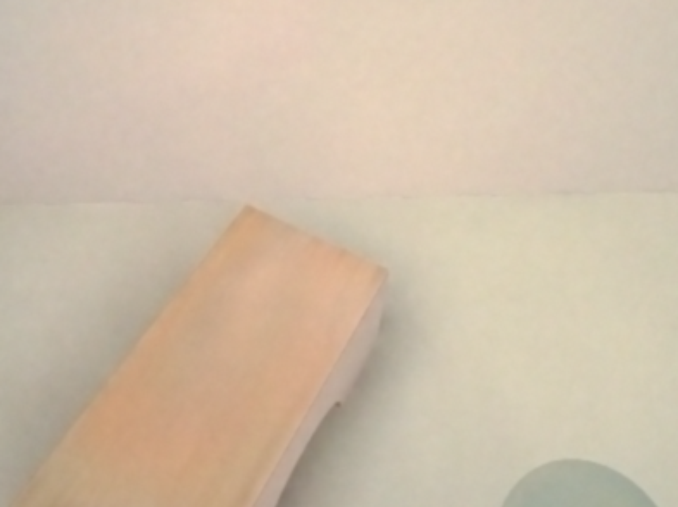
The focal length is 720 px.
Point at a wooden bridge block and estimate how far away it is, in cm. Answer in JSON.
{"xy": [269, 349], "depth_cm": 11.3}
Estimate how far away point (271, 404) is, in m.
0.11
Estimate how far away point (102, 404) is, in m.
0.10
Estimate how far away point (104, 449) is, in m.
0.10
